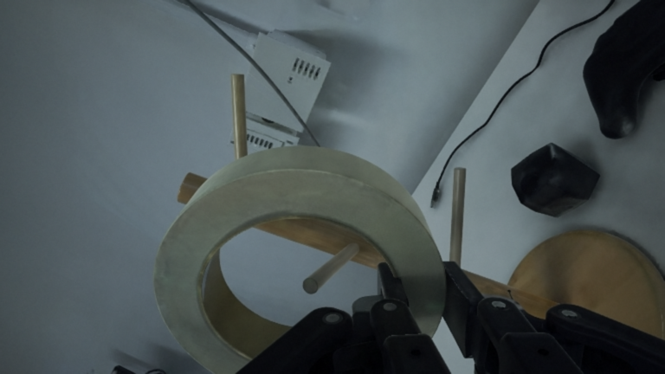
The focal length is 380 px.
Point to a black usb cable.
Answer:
[435,194]

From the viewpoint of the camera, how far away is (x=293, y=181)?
0.129 metres

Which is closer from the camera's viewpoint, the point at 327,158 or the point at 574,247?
the point at 327,158

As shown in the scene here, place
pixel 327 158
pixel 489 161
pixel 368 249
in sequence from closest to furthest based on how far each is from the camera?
pixel 327 158 → pixel 368 249 → pixel 489 161

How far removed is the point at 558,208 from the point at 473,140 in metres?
0.266

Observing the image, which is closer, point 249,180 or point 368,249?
point 249,180

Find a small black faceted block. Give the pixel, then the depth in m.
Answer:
[546, 171], 0.358 m

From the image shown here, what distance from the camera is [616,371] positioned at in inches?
4.16

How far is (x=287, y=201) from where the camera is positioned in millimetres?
132

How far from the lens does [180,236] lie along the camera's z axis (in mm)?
139

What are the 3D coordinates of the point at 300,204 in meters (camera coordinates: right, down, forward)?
(-0.011, 0.006, 0.133)

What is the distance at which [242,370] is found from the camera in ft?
0.296

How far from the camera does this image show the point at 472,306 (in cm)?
12.6

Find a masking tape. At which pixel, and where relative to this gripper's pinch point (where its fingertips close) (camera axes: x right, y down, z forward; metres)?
(190, 276), offset (-0.090, -0.007, -0.018)

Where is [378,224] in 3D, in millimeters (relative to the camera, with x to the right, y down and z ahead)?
(17, 13, 136)

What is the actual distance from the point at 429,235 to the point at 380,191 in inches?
1.02

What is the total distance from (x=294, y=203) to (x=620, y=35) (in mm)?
367

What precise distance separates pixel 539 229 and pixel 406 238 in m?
0.339

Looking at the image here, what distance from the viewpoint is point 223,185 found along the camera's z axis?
13.0 centimetres

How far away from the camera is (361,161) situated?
0.147m
